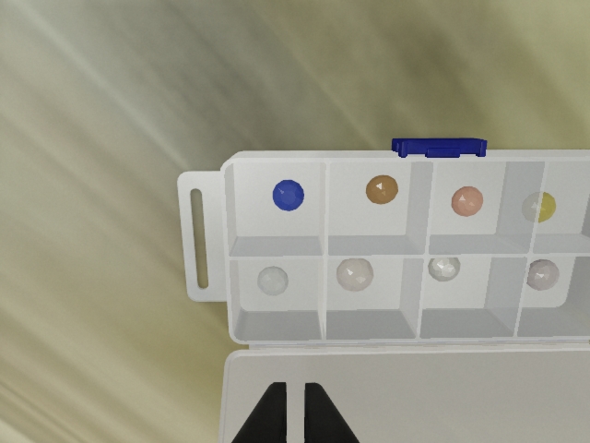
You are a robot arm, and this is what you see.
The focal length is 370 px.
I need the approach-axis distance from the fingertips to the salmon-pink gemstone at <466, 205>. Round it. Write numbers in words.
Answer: Six centimetres
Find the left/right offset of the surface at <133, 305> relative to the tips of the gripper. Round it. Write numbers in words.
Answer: Left: six centimetres
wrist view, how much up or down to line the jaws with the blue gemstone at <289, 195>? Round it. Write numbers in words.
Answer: Up: three centimetres
